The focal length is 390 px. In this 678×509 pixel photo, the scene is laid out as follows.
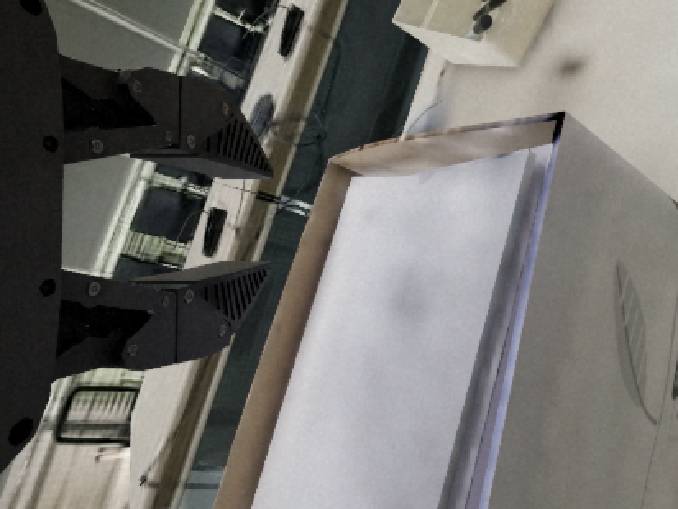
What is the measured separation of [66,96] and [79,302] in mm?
49

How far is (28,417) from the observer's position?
77mm

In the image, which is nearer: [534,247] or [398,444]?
[534,247]

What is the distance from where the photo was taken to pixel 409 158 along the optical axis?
264mm

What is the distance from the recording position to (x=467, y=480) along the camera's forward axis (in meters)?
0.137

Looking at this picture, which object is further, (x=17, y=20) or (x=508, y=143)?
(x=508, y=143)

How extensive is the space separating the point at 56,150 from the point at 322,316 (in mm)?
245

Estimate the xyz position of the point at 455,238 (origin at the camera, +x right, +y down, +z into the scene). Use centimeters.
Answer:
(6.0, -0.9, 17.3)

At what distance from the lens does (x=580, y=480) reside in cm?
16.1

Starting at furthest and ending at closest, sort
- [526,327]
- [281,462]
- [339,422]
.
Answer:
[281,462] > [339,422] > [526,327]

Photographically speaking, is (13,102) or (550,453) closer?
(13,102)

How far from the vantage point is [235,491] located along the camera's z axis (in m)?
0.355

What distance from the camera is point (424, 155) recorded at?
0.246 meters

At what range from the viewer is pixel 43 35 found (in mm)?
72

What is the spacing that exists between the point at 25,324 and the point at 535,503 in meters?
0.168

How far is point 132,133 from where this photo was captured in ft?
0.372

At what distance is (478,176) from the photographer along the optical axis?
16.8 centimetres

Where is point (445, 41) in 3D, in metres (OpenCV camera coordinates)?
(0.161, -0.298, 0.485)

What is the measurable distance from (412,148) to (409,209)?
4.1 centimetres

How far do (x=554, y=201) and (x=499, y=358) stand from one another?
0.205 feet

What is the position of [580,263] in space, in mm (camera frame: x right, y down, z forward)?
(105, 3, 145)

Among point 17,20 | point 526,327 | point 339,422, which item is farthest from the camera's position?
point 339,422

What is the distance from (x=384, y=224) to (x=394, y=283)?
0.055 metres
